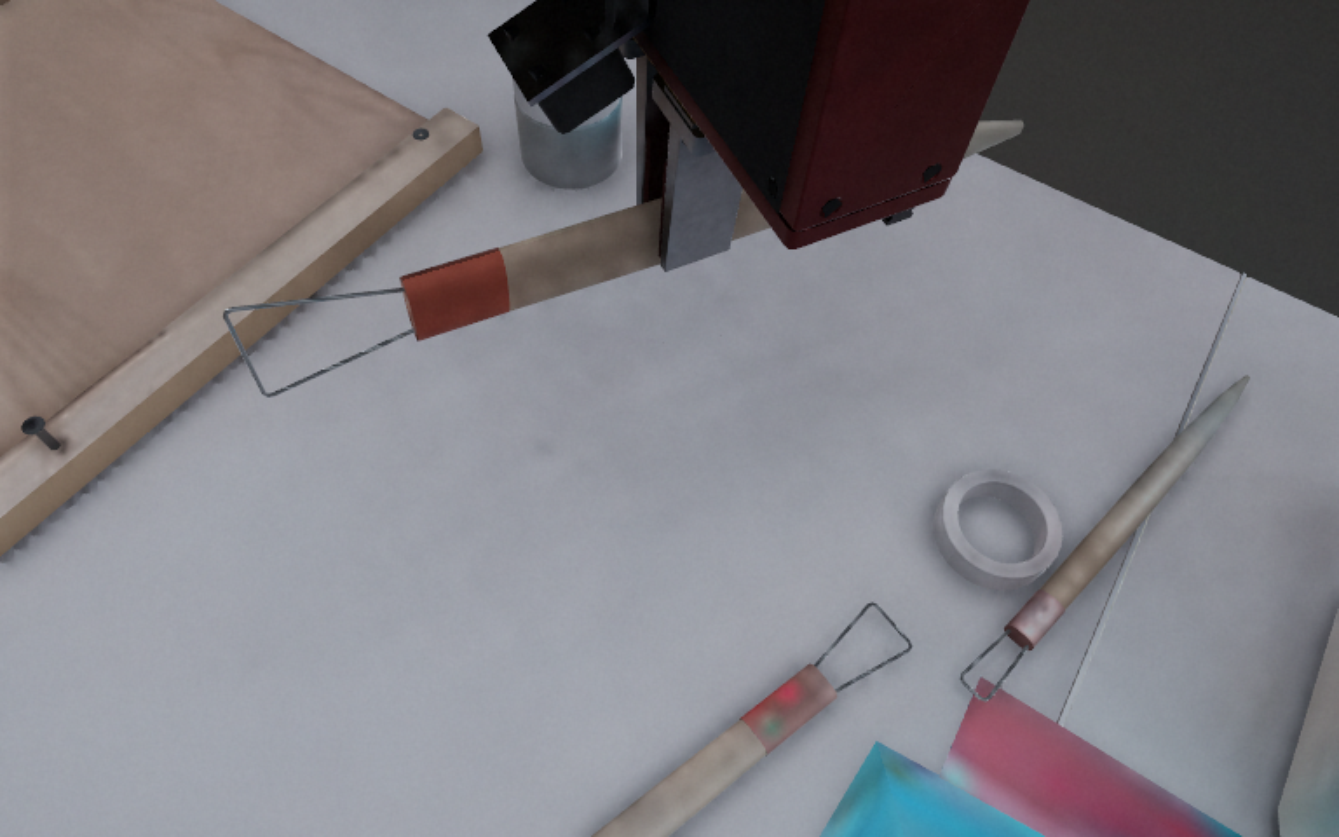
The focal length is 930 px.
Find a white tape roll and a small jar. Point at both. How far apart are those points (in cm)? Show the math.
White tape roll: pixel (1043, 534), depth ≈ 35.3 cm
Small jar: pixel (598, 154), depth ≈ 43.3 cm
Difference across the image ≈ 24.1 cm
Depth difference = 43.3 - 35.3 = 8.0 cm
Straight-line distance = √(difference across the image² + depth difference²) = √(24.1² + 8.0²) = 25.4 cm
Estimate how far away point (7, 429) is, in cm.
36.3
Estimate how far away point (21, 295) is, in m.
0.396
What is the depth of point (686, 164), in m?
0.266
